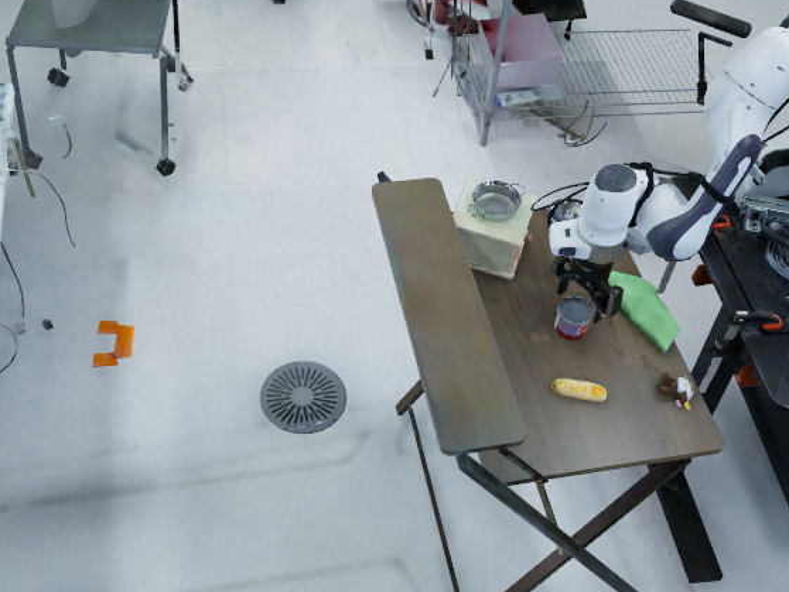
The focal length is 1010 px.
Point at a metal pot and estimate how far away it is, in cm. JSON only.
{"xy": [497, 214], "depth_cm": 205.6}
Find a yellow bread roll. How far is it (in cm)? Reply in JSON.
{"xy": [559, 386], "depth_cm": 187.0}
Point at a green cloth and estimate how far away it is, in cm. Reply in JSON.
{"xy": [646, 315], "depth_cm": 201.1}
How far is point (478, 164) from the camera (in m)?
3.396
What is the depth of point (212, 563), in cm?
232.3
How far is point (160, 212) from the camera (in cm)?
312.6
